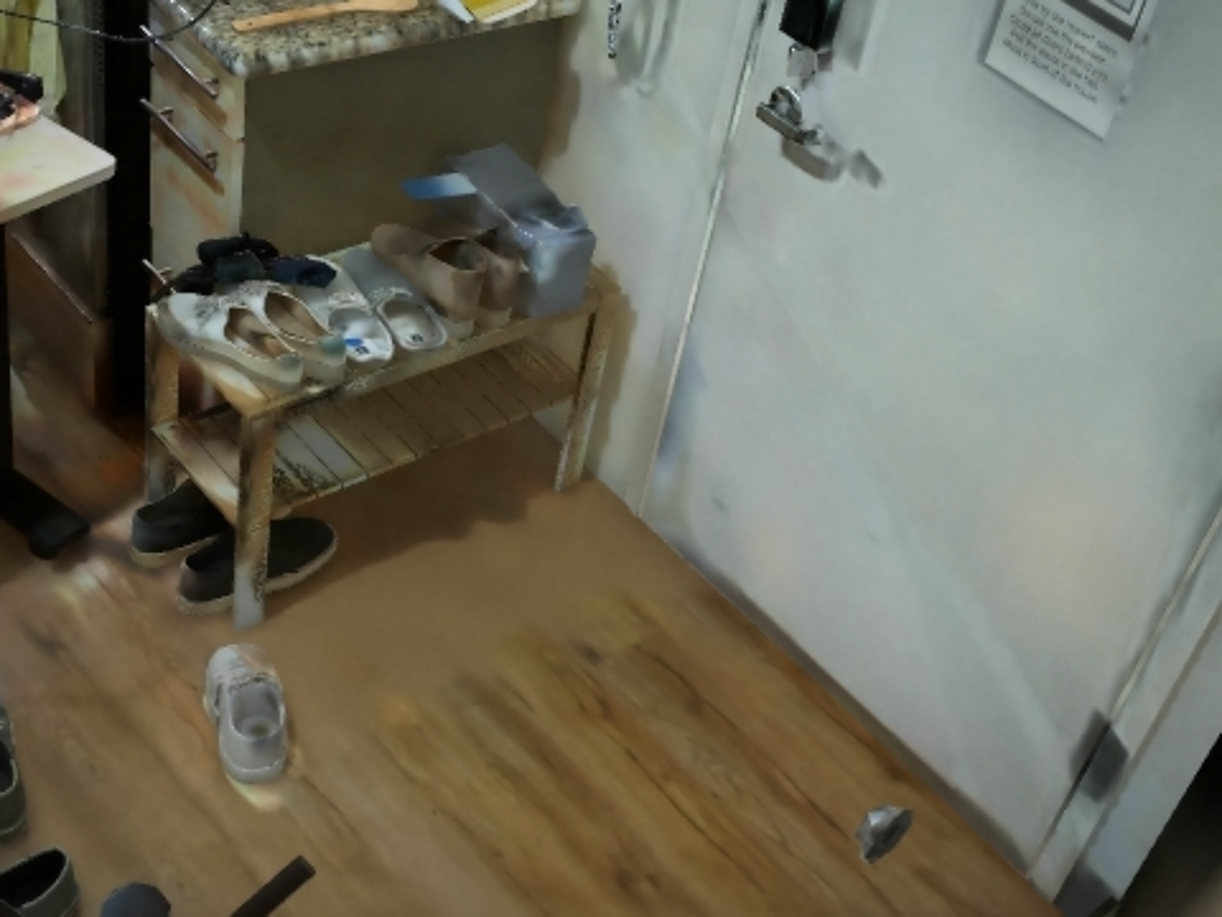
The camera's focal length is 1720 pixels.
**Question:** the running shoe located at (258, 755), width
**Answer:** 0.11m

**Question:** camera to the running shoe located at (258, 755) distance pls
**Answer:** 2.45m

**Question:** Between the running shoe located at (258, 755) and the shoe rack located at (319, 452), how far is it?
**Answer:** 0.50m

